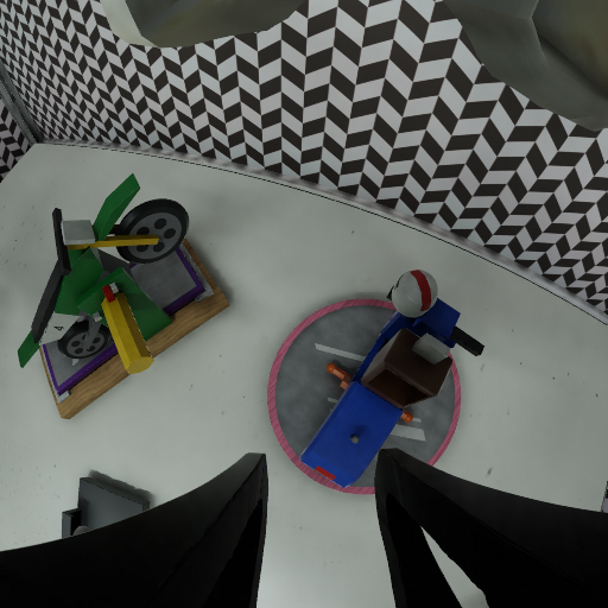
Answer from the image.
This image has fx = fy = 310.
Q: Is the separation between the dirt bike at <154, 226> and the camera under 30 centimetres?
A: Yes.
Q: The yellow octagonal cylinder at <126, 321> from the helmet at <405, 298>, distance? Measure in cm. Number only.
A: 16.0
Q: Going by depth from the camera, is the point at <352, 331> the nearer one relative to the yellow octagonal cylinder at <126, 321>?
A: No.
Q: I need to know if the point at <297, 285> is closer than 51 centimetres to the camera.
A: Yes.
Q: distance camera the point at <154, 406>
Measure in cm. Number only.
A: 23.8
